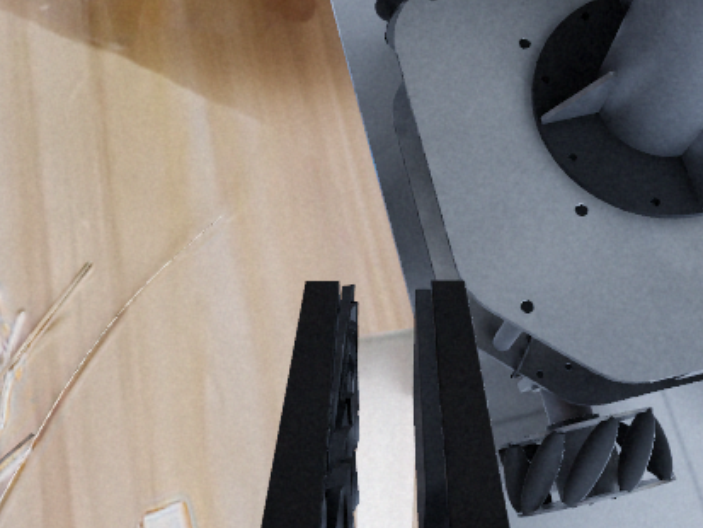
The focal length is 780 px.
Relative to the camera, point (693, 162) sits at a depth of 70.3 cm.
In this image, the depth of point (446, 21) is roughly 79.0 cm.
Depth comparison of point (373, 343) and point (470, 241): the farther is point (470, 241).
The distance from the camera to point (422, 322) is 13.9 cm.
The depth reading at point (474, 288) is 70.3 cm.
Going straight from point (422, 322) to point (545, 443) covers 70.1 cm.
